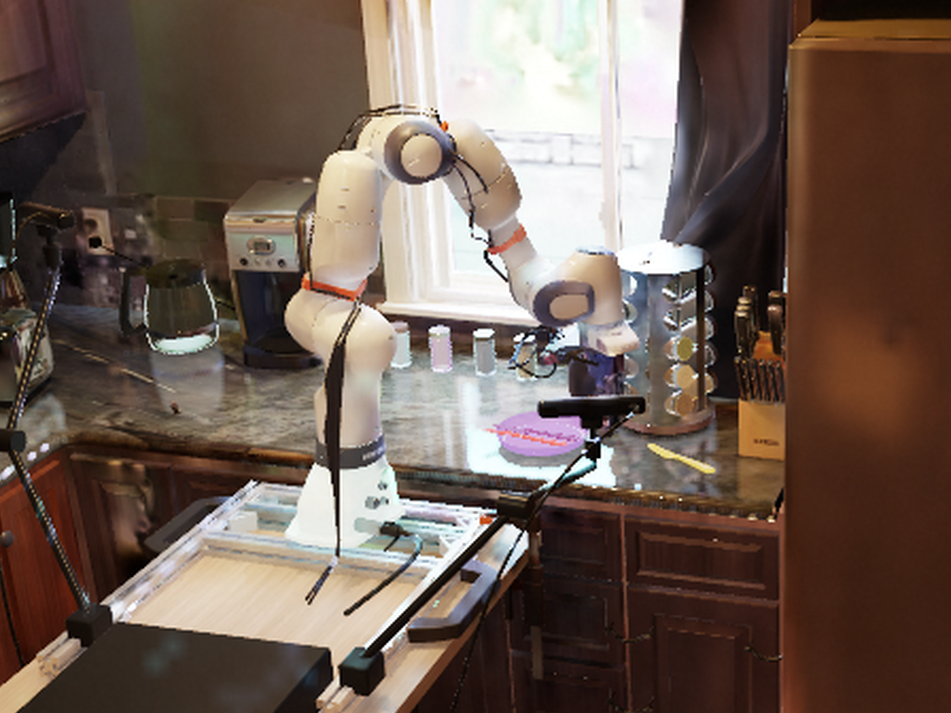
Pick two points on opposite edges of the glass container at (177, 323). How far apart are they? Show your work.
Real size: about 22.5 cm
Opposite edges: (119, 310), (216, 310)
Size in pixels = 216 - 119 = 97 px
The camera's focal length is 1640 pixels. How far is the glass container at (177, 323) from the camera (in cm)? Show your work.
Distance = focal length * real size / size in pixels = 1640 * 22.5 / 97 = 380.4 cm
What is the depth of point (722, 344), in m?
3.312
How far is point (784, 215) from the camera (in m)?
3.222
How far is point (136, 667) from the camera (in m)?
2.366
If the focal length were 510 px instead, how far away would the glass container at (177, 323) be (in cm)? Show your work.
Distance = focal length * real size / size in pixels = 510 * 22.5 / 97 = 118.3 cm
